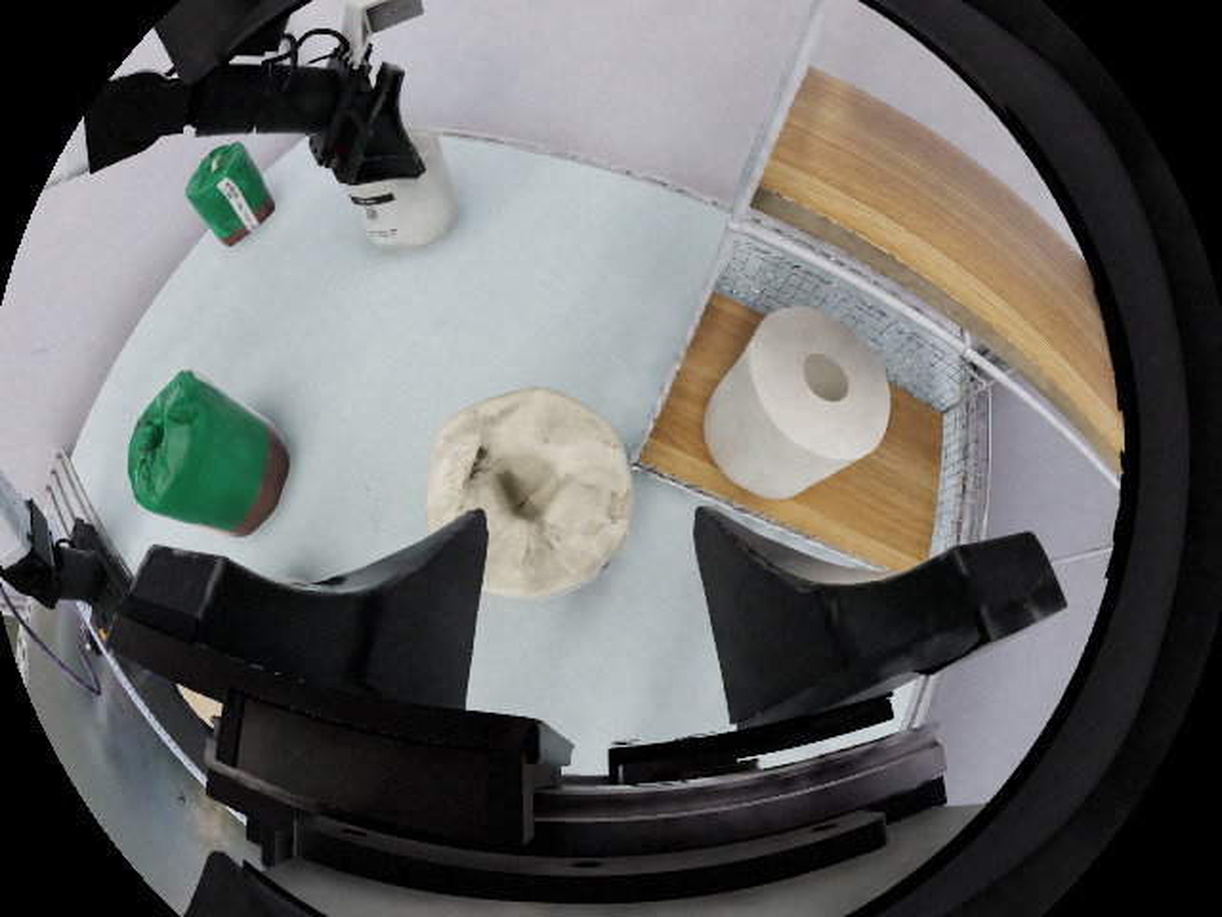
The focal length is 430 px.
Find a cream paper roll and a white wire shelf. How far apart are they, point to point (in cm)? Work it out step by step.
Cream paper roll: pixel (543, 486), depth ≈ 23.8 cm
White wire shelf: pixel (783, 86), depth ≈ 7.1 cm
Difference in the image plane ≈ 13.1 cm
Depth difference = 23.8 − 7.1 = 16.7 cm
Straight-line distance = √(difference in the image plane² + depth difference²) = √(13.1² + 16.7²) = 21.2 cm
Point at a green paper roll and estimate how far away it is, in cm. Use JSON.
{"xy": [212, 486], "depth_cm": 22.6}
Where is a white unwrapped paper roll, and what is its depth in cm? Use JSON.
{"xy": [766, 409], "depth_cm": 24.1}
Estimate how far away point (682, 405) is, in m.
0.350
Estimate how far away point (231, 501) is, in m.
0.250
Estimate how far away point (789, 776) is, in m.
0.029
